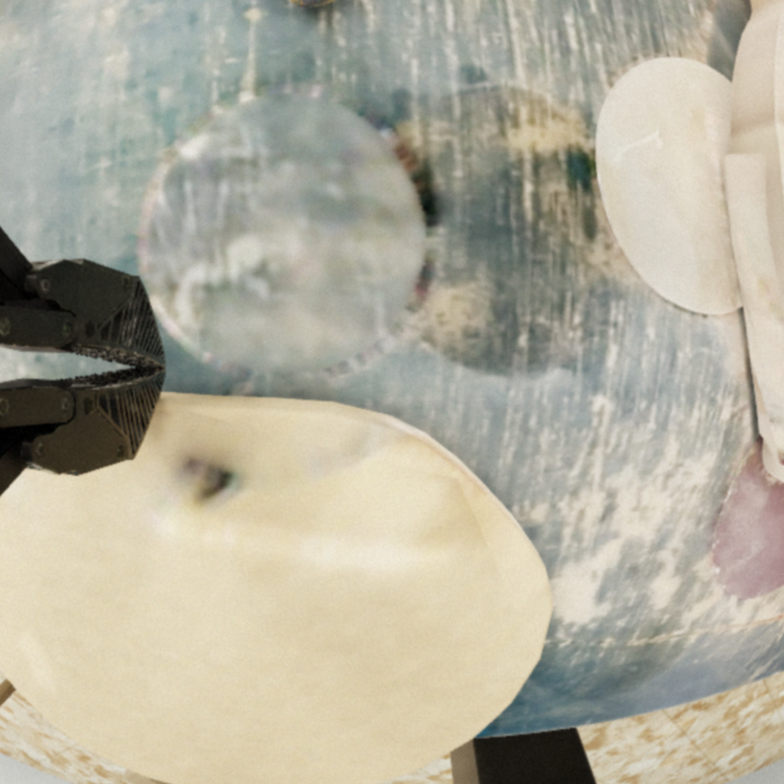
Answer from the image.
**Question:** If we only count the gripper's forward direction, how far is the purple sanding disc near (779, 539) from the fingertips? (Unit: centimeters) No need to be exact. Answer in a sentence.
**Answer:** Looking down the gripper's axis, the fingertips are behind the purple sanding disc near (779, 539) by 3 centimeters.

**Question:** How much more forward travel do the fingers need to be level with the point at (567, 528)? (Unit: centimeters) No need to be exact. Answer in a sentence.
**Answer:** Depth-wise, along the approach, the point at (567, 528) lies in front of the fingers by 3 centimeters.

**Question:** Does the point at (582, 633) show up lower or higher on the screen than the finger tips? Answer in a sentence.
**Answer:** In the shot, the point at (582, 633) appears lower than the finger tips.

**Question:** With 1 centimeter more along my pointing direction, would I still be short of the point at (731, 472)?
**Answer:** yep

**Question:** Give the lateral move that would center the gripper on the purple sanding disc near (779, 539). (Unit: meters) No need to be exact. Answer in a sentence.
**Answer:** To be in line with the purple sanding disc near (779, 539), the fingertips should slide 0.34 meters to the right.

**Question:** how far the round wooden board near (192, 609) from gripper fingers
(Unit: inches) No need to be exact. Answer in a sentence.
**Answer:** The round wooden board near (192, 609) is located 5 inches from the end effector's fingertips.

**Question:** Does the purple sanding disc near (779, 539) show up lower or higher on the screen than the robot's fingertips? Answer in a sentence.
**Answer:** In the photo, the purple sanding disc near (779, 539) appears lower than the robot's fingertips.

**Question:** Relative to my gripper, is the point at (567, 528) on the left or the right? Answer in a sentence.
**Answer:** In the photo, the point at (567, 528) is found to the right of the gripper.

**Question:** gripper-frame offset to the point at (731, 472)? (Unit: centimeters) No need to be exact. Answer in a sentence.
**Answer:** Using the gripper's own axes, the move from the fingertips to the point at (731, 472) is 29 centimeters to the right, 5 centimeters down and 2 centimeters forward.

